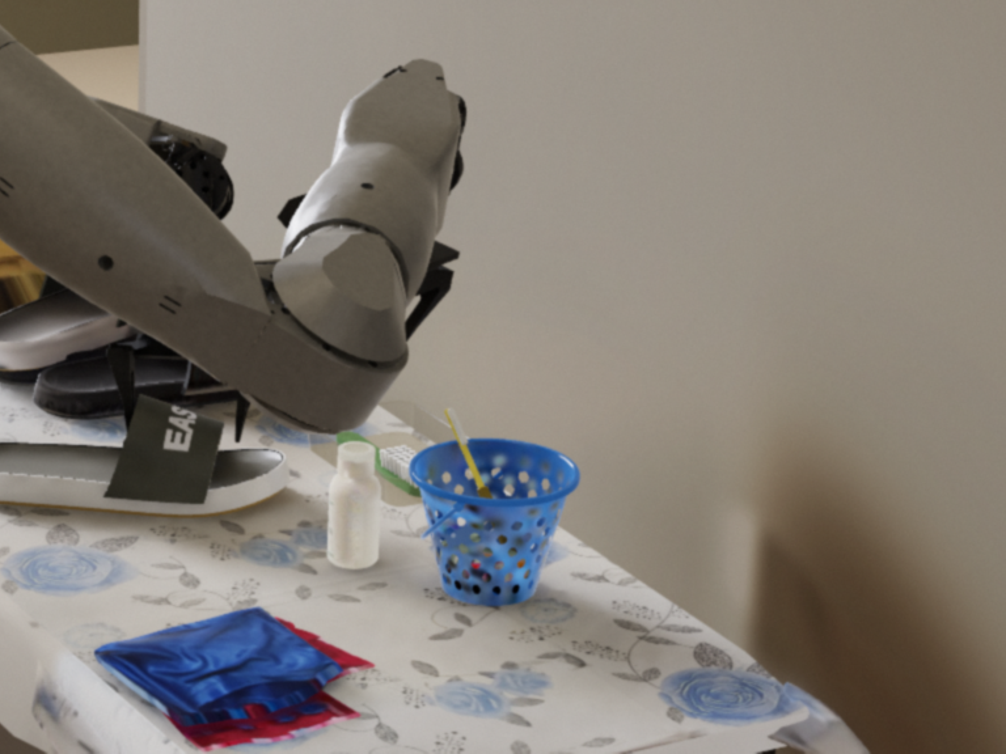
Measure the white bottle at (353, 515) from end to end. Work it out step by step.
Physical size ≈ 7.8 cm
Opposite edges: (352, 569), (355, 479)
Apparent size = √((355 - 352)² + (569 - 479)²) = 90 px
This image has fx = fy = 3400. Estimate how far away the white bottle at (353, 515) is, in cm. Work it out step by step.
Depth = focal length × physical size / apparent size = 3400 × 7.8 / 90 = 294.7 cm
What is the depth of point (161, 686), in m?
2.568
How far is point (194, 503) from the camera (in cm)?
291.2
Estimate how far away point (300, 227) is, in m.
2.442
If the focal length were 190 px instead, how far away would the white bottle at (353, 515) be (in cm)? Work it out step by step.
Depth = focal length × physical size / apparent size = 190 × 7.8 / 90 = 16.5 cm
